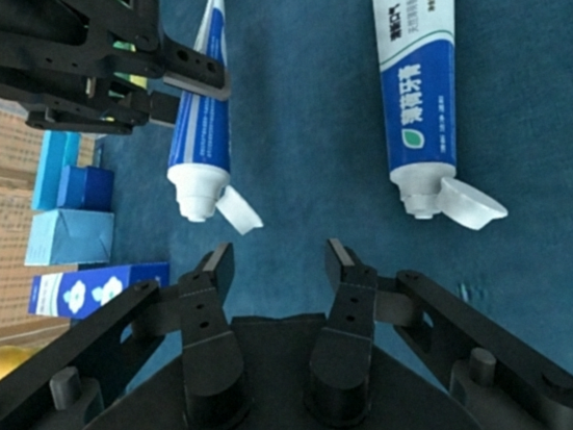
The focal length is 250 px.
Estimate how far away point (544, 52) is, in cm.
15.2
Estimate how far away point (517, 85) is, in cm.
15.6
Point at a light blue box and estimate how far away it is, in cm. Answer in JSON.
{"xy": [54, 234], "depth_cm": 31.4}
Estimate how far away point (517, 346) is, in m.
0.065
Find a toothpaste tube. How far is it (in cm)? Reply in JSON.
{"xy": [410, 127], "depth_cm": 15.1}
